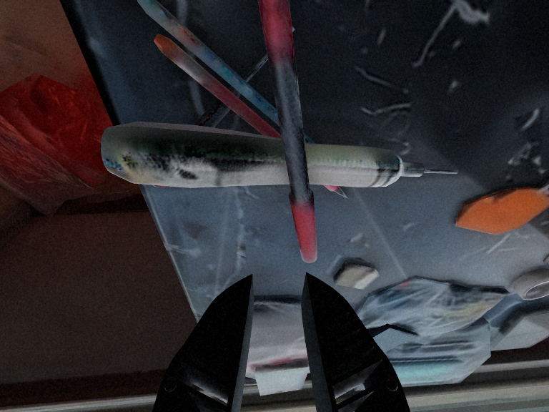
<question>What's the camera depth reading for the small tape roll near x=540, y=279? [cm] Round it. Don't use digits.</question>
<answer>twenty-eight centimetres</answer>
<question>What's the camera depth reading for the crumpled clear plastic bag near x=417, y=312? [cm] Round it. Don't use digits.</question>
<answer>thirty centimetres</answer>
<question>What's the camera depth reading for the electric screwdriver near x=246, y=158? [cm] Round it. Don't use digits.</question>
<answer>thirteen centimetres</answer>
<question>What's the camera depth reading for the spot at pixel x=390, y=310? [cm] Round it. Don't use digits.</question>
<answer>thirty centimetres</answer>
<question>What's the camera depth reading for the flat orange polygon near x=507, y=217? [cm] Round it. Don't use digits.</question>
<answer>twenty-two centimetres</answer>
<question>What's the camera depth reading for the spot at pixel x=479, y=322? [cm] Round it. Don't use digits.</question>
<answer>thirty-five centimetres</answer>
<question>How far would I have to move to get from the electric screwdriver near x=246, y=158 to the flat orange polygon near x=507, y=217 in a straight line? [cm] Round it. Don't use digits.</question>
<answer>twenty-five centimetres</answer>
